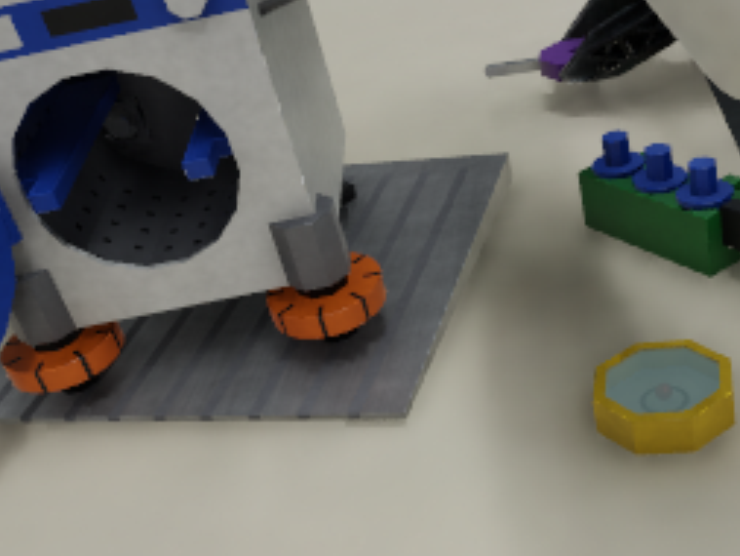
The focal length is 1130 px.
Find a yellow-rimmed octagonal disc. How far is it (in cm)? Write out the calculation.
Position in the image: (653, 408)
Edge pixels: (594, 401), (733, 393)
Size in the image = sqrt((733 - 594)**2 + (401 - 393)**2) = 139 px
Physical size ~ 4.5 cm
Distance from the camera = focal length * physical size / size in the image = 1130 * 4.5 / 139 = 36.6 cm
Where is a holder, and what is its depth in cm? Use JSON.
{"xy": [656, 232], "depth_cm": 47.2}
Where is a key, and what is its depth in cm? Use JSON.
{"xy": [563, 51], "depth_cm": 63.5}
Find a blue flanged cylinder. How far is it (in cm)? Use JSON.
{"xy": [703, 174], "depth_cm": 44.6}
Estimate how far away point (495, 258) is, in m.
0.503
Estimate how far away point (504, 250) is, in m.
0.509
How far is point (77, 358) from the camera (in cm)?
43.2
